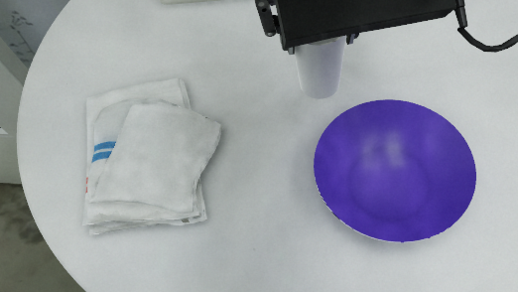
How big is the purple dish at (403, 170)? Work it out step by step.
Real size ~ 20.2 cm
Edge pixels: (313, 170), (476, 170)
Apparent size = 476 - 313 = 163 px
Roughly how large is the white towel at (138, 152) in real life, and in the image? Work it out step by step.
Real size ~ 15.6 cm
Edge pixels: (94, 147), (209, 160)
Apparent size = sqrt((209 - 94)**2 + (160 - 147)**2) = 116 px
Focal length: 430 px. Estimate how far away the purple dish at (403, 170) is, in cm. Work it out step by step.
Distance = focal length * real size / apparent size = 430 * 20.2 / 163 = 53.3 cm
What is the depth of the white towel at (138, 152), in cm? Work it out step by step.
Distance = focal length * real size / apparent size = 430 * 15.6 / 116 = 57.8 cm
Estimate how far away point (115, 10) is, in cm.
74.3
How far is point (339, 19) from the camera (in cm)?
31.0
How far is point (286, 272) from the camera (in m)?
0.52
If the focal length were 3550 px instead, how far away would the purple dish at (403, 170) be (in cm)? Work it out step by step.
Distance = focal length * real size / apparent size = 3550 * 20.2 / 163 = 439.9 cm
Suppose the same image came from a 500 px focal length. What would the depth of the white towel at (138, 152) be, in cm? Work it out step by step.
Distance = focal length * real size / apparent size = 500 * 15.6 / 116 = 67.2 cm
